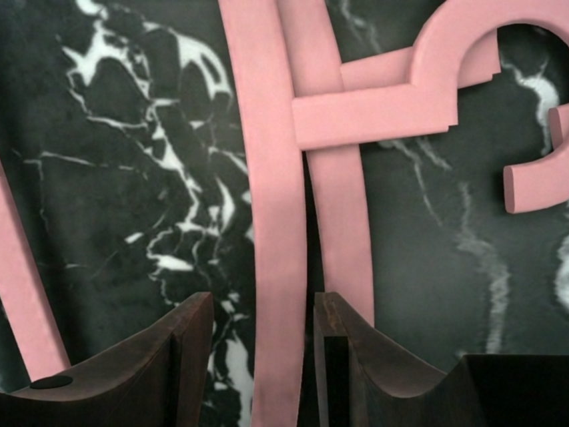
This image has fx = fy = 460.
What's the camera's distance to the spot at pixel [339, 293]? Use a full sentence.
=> The camera sees the spot at pixel [339, 293] at a depth of 150 mm.
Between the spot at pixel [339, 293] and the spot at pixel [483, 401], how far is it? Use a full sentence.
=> Measured point to point, the spot at pixel [483, 401] and the spot at pixel [339, 293] are 117 mm apart.
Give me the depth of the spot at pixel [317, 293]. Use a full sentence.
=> The photo places the spot at pixel [317, 293] at a depth of 144 mm.
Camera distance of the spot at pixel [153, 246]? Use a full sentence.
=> Seen from the camera, the spot at pixel [153, 246] lies at a depth of 165 mm.
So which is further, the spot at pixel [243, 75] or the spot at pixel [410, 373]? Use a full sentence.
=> Of the spot at pixel [243, 75] and the spot at pixel [410, 373], the one sitting further away is the spot at pixel [243, 75].
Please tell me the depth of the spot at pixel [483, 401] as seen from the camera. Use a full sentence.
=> Looking through the camera, the spot at pixel [483, 401] is about 33 mm away.
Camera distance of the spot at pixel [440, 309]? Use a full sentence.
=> Seen from the camera, the spot at pixel [440, 309] lies at a depth of 162 mm.
